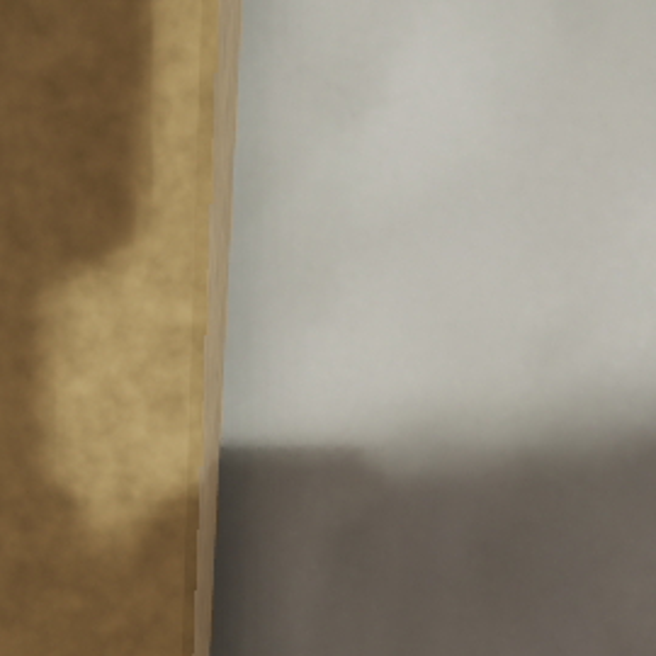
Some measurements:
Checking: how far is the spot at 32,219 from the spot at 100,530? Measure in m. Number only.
0.032

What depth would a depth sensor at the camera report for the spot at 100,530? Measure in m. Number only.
0.160

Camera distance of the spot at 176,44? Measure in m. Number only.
0.156

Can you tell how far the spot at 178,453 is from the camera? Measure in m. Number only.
0.159

